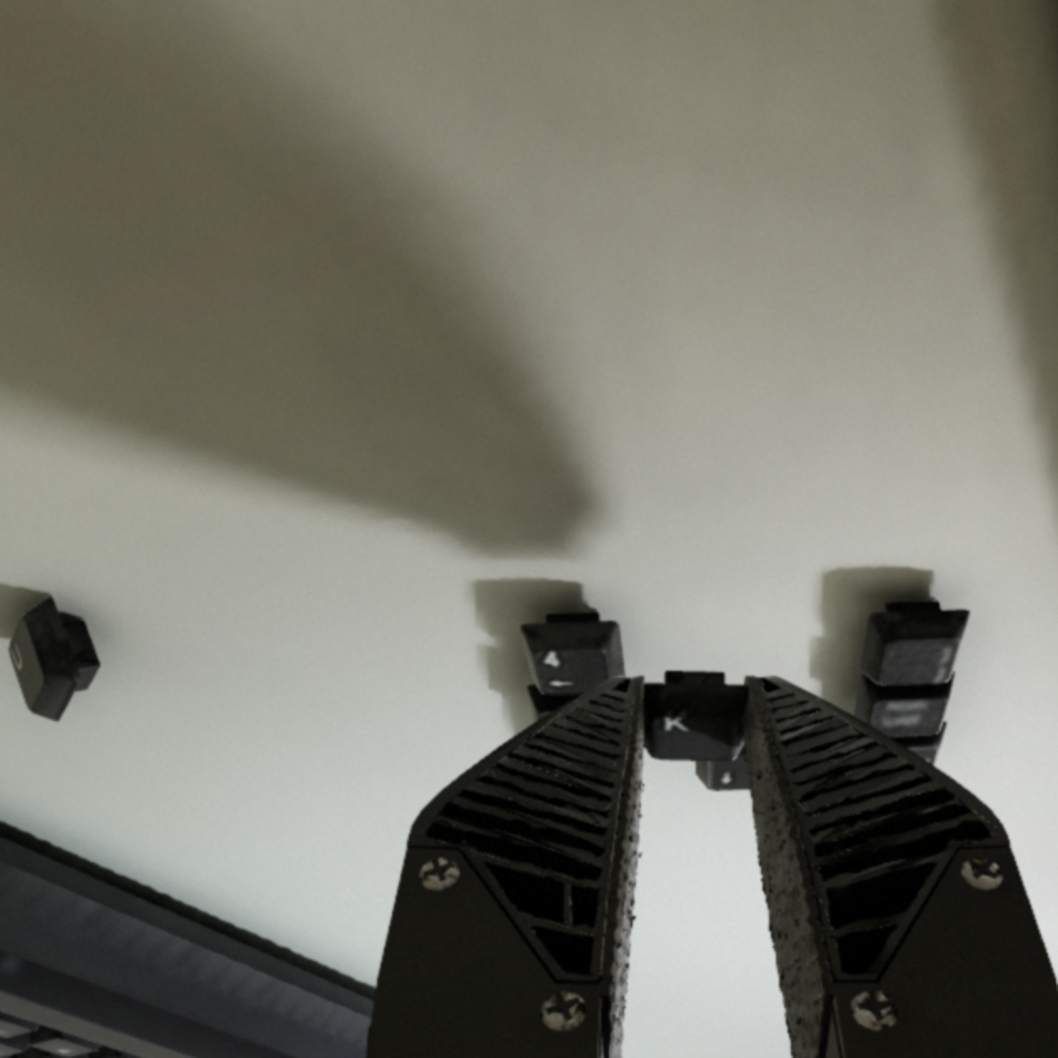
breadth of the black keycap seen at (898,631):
1.7 cm.
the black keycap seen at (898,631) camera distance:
18.7 cm.
